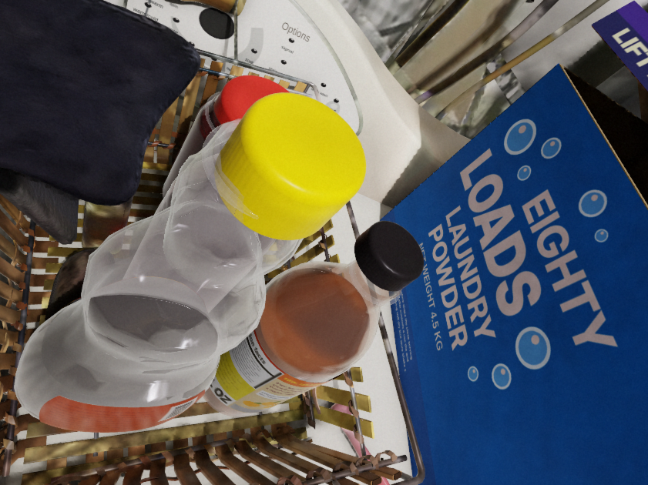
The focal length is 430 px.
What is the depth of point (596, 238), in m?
0.268
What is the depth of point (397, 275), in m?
0.182
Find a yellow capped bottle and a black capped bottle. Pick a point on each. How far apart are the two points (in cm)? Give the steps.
Yellow capped bottle: at (192, 309), depth ≈ 13.5 cm
Black capped bottle: at (309, 337), depth ≈ 20.9 cm
Difference in the image plane ≈ 5.1 cm
Depth difference = 20.9 - 13.5 = 7.4 cm
Straight-line distance = sqrt(difference in the image plane^2 + depth difference^2) = sqrt(5.1^2 + 7.4^2) = 9.0 cm
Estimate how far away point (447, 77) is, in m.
0.846
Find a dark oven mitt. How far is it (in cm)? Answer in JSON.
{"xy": [12, 88], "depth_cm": 23.7}
